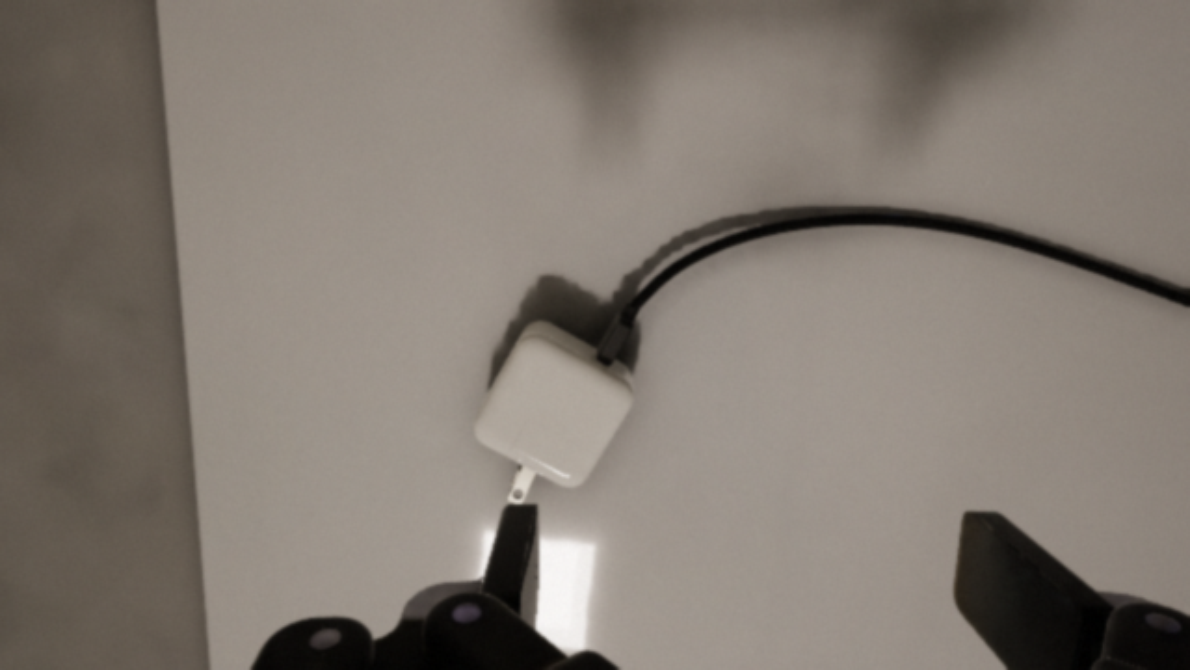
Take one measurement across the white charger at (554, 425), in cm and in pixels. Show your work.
True size ~ 4.5 cm
Edge pixels: (489, 389), (602, 452)
Apparent size = sqrt((602 - 489)**2 + (452 - 389)**2) = 129 px
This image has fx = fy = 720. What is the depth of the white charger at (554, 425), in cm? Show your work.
Distance = focal length * true size / apparent size = 720 * 4.5 / 129 = 25.1 cm
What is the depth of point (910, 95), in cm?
24.7
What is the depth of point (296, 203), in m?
0.258
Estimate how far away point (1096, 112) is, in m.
0.248
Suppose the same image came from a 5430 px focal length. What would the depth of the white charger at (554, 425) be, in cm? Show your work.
Distance = focal length * true size / apparent size = 5430 * 4.5 / 129 = 189.4 cm
